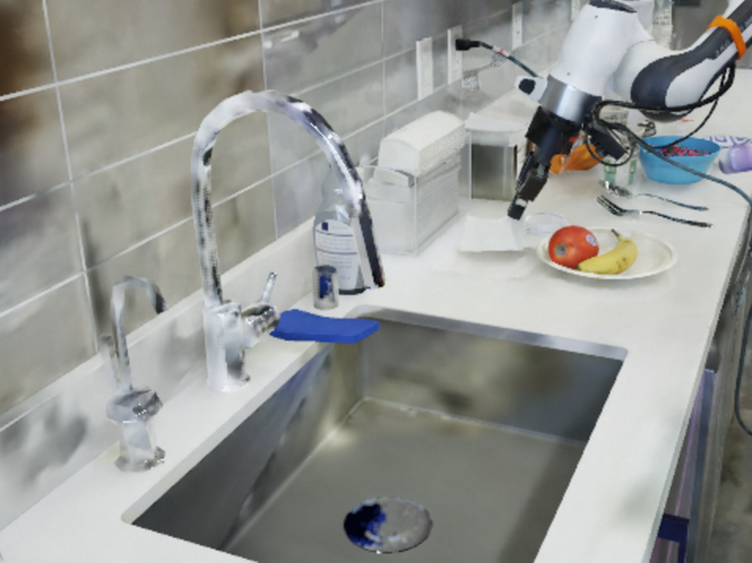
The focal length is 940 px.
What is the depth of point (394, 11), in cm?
167.8
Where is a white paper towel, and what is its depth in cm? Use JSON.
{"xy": [505, 251], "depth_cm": 160.0}
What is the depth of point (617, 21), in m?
1.35
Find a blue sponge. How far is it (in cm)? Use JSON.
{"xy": [325, 330], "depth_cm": 131.2}
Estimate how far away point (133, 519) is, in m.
0.97
